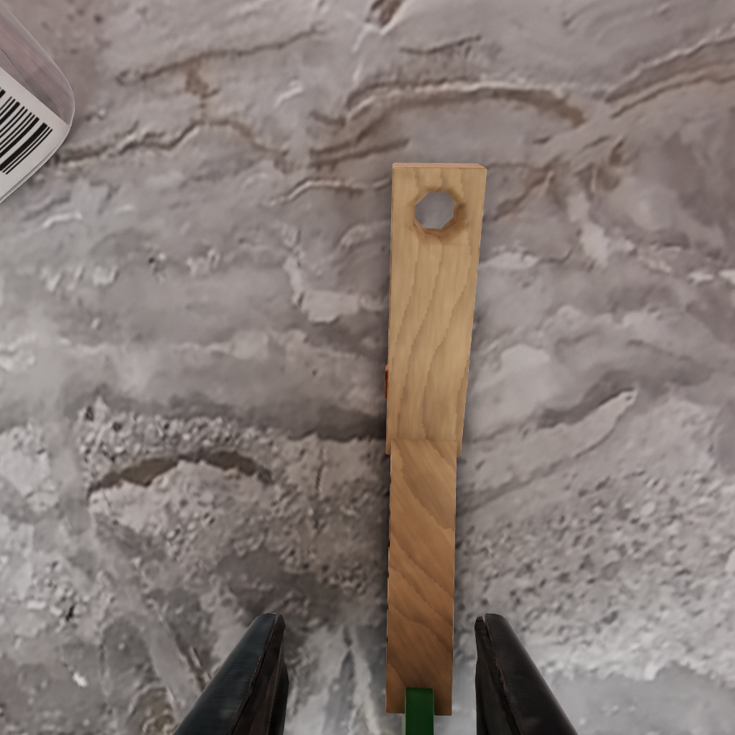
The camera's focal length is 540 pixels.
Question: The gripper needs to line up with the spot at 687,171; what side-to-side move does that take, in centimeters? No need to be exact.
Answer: 6 cm right.

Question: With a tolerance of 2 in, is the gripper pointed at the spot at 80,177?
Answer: No.

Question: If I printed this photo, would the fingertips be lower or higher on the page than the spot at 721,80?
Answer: Lower.

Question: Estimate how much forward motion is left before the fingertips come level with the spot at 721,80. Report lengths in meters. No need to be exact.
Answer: Approx. 0.07 m.

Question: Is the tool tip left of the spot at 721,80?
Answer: Yes.

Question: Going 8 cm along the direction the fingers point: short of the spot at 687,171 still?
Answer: No.

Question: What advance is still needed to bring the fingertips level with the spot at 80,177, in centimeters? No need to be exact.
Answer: Approx. 6 cm.

